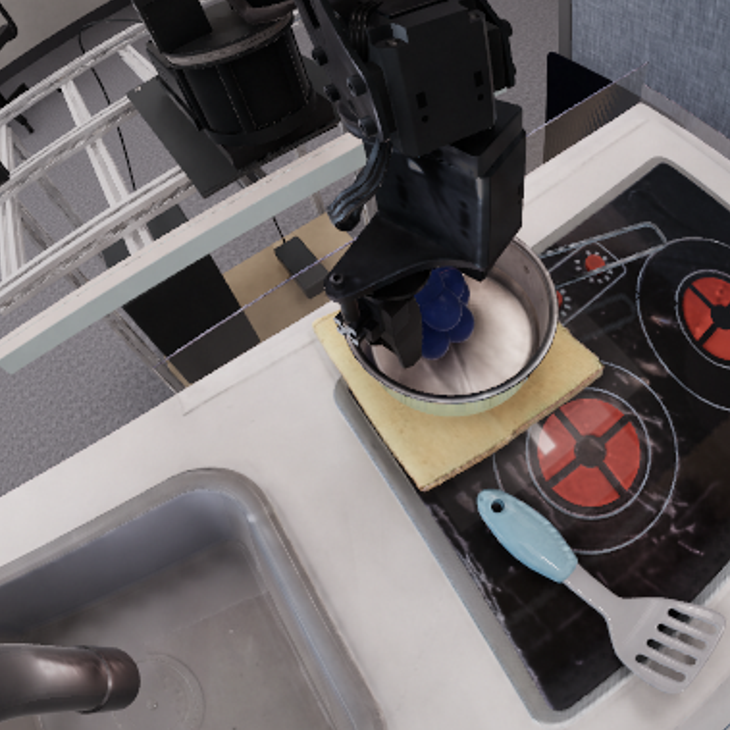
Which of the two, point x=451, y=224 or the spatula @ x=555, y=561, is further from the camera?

spatula @ x=555, y=561

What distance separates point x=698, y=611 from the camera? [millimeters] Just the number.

166

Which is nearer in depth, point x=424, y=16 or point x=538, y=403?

point x=424, y=16

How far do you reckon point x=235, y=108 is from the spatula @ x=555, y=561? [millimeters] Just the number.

318

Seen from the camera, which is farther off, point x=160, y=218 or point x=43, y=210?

point x=43, y=210

